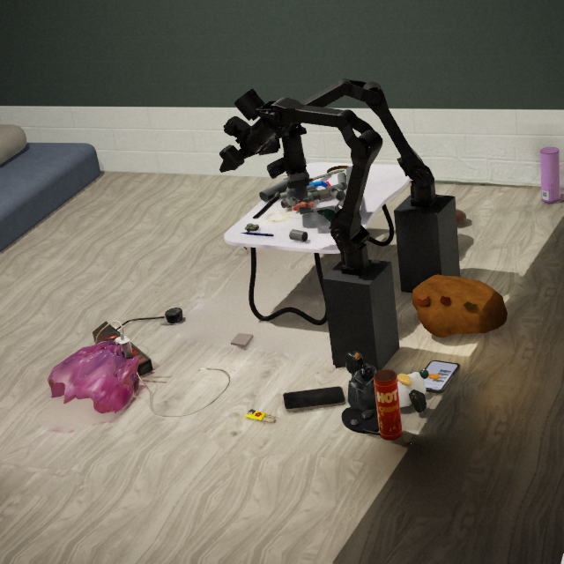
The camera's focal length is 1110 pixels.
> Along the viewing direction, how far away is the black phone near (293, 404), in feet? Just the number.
9.6
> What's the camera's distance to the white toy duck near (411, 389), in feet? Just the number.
9.4
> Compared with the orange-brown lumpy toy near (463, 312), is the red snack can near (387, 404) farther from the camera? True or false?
false
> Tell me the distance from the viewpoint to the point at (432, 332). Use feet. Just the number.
10.3
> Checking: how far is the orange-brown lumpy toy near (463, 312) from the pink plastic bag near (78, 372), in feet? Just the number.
3.5
